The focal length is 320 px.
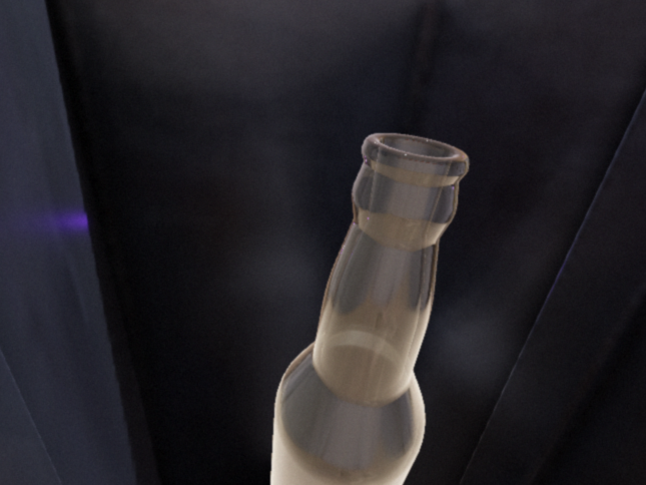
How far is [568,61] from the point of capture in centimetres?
9.1

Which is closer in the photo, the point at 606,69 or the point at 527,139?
the point at 606,69

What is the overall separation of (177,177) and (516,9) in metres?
0.133

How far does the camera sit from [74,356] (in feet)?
0.267

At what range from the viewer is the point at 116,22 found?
106mm

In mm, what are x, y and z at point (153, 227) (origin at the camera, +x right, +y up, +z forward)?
(-66, 5, 131)

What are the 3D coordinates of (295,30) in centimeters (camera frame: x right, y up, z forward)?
(-1.0, 8.0, 12.4)

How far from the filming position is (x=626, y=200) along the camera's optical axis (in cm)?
7.4

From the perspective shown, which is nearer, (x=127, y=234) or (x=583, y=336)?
(x=583, y=336)

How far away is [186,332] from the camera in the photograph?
15.2cm

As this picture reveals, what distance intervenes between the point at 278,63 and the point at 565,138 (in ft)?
0.335

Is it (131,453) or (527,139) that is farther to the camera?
(131,453)

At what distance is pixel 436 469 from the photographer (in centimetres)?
14.5

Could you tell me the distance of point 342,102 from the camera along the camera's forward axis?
14.0 centimetres

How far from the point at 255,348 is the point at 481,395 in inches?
4.31

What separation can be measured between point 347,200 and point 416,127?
1.88 inches

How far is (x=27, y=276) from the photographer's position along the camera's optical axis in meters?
0.064
